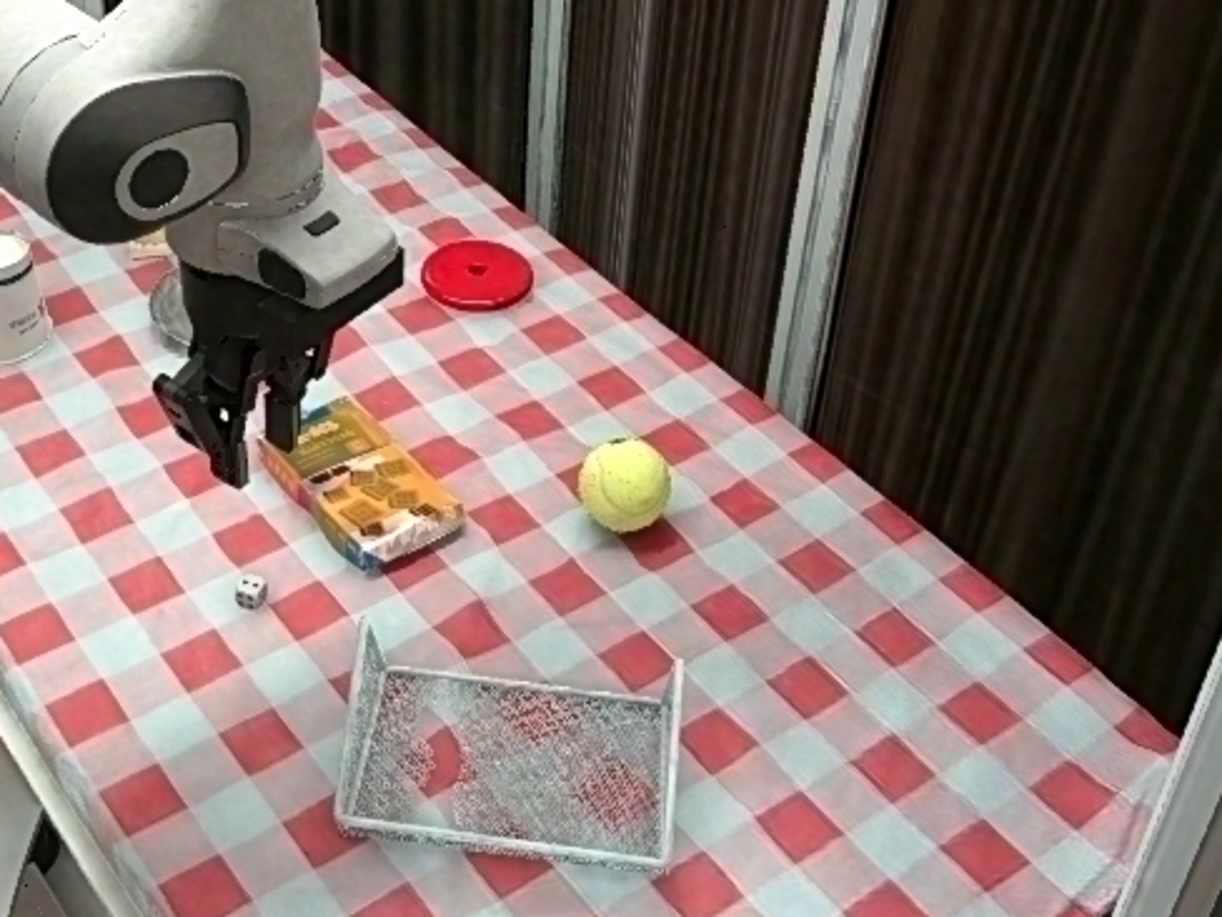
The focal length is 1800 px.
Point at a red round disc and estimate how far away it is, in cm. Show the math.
Location: (502, 281)
Endpoints: (421, 276), (532, 276)
Apparent span = 532 - 421 = 111 px
Actual span ~ 9.5 cm
Depth = focal length * actual span / apparent span = 1800 * 9.5 / 111 = 154.1 cm
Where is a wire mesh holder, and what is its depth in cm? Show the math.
Location: (379, 665)
Endpoints: (346, 725), (676, 766)
Apparent span = sqrt((676 - 346)**2 + (766 - 725)**2) = 333 px
Actual span ~ 20.9 cm
Depth = focal length * actual span / apparent span = 1800 * 20.9 / 333 = 113.0 cm
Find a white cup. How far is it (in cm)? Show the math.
Location: (18, 324)
Endpoints: (7, 230), (7, 365)
Apparent span = 365 - 230 = 135 px
Actual span ~ 10.6 cm
Depth = focal length * actual span / apparent span = 1800 * 10.6 / 135 = 141.3 cm
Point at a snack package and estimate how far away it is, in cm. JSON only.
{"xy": [356, 504], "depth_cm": 128.9}
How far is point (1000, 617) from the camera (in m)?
1.257
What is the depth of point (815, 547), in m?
1.313
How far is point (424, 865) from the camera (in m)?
1.069
